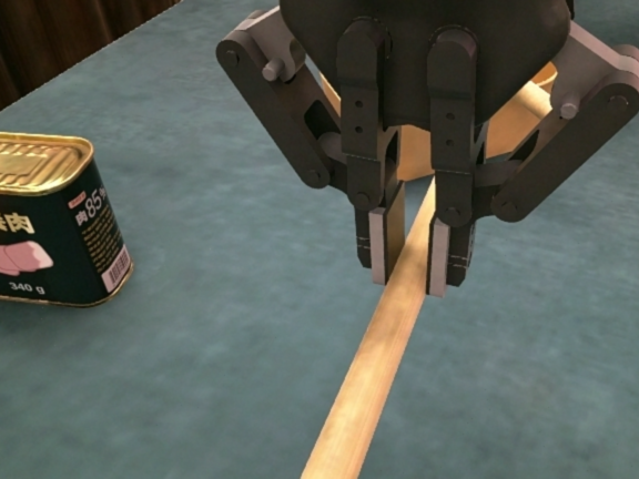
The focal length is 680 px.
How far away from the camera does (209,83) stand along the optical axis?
0.617 meters

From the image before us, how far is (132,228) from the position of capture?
0.464 metres

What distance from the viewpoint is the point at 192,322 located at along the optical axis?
393 millimetres

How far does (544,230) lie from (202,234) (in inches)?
8.76

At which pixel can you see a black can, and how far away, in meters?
(33, 223), 0.370 meters

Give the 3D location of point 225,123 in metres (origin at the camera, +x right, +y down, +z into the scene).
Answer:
(-0.077, -0.095, 0.561)

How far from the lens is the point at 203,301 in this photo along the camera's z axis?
406 millimetres

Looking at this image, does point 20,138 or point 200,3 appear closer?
point 20,138

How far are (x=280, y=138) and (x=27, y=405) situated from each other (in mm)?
224

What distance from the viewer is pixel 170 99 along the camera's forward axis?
0.600 metres

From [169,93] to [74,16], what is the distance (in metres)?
0.385

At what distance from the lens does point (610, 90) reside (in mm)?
177

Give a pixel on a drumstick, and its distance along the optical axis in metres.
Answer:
(344,454), 0.197 metres

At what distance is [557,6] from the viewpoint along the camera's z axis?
0.566 ft

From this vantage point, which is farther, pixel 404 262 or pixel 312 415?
pixel 312 415

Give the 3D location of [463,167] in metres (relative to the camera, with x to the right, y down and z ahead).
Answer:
(0.044, -0.022, 0.204)

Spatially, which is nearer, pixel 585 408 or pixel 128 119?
pixel 585 408

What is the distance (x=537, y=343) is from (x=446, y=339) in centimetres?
4.8

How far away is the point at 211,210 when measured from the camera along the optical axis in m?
0.473
